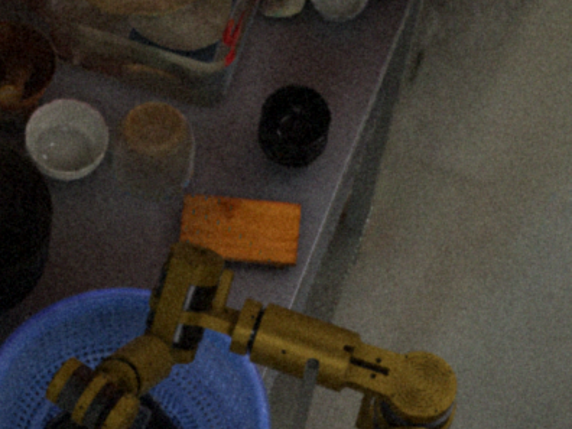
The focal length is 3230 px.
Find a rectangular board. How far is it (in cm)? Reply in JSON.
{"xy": [266, 241], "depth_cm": 458.4}
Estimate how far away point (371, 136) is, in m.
5.463
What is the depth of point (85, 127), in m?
4.654
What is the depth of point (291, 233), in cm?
459.1
